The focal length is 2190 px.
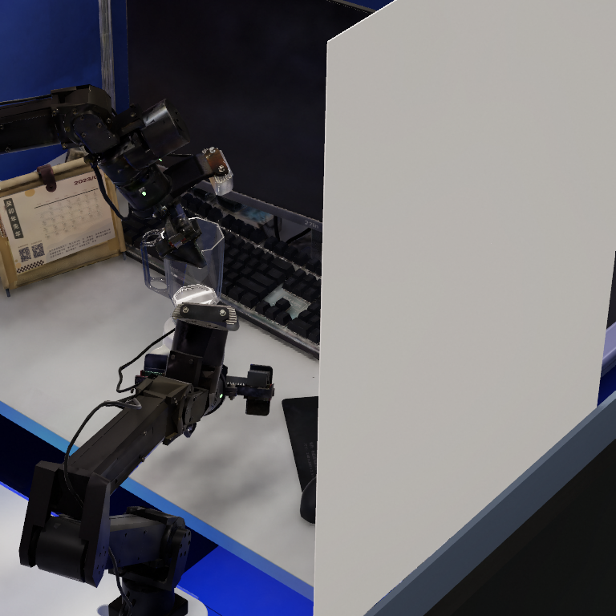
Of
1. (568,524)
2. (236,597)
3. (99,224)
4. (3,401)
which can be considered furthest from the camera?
(236,597)

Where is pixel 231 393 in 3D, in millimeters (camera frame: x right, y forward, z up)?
(-91, 2596, -101)

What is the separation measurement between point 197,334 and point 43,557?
355 mm

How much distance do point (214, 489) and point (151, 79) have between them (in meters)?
0.618

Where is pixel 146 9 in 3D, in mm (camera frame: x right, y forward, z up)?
(-221, 2994, 409)

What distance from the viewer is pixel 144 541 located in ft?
7.998

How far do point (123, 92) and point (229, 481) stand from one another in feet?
2.829

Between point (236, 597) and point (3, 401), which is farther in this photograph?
point (236, 597)

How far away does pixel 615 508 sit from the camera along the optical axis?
2.219 meters

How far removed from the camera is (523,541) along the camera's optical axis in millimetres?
2073

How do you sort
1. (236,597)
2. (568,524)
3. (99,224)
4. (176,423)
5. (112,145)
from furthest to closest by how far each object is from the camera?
(236,597) > (99,224) > (112,145) > (176,423) > (568,524)

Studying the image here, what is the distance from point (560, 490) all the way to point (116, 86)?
4.942 feet

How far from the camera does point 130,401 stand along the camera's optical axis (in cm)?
241.3

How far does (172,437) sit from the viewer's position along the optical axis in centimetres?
243.8

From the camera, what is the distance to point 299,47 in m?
2.884

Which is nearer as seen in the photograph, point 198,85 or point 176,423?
point 176,423

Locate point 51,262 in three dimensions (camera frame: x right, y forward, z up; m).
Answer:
(-0.368, 3.144, 0.065)

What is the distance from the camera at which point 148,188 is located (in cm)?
271.3

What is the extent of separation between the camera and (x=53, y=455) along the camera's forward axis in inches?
130.49

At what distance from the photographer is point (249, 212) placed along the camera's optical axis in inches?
127.49

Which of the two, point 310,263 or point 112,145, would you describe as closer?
point 112,145

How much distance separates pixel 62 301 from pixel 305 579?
663mm

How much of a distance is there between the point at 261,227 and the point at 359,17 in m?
0.502
